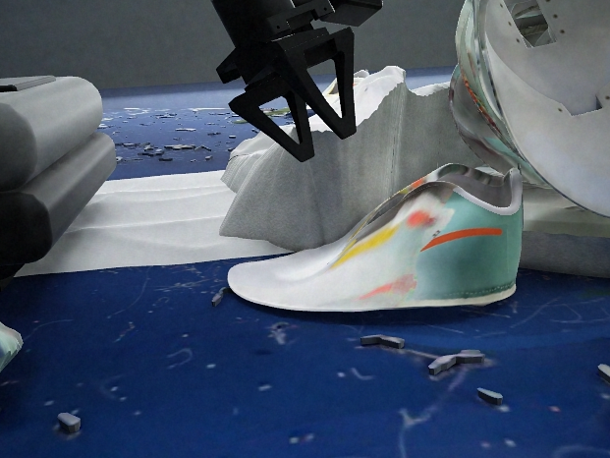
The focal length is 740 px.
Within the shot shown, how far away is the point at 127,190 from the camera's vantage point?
125.0 cm

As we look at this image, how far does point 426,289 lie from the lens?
2.062ft

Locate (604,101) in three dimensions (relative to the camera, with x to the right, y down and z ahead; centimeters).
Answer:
(29.0, -12.3, 71.5)

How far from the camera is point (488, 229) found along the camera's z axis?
2.103ft

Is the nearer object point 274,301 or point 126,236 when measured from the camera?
point 274,301

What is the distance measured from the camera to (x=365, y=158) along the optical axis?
77.2cm

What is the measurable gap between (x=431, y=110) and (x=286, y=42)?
514mm

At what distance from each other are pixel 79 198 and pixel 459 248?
442 mm

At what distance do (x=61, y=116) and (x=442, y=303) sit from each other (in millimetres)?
474

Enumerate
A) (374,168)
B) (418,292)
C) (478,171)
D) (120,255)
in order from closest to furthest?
(418,292)
(478,171)
(374,168)
(120,255)

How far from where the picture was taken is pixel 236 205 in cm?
93.0

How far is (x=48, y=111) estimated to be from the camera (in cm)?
78.3

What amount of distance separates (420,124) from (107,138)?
18.32 inches

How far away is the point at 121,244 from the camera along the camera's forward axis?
0.923 meters

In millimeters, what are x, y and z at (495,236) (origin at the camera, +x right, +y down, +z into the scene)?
(165, 6, 642)

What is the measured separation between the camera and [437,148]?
105.1 cm

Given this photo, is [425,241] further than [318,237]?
No

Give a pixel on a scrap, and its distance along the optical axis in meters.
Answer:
(433, 367), 0.535 meters
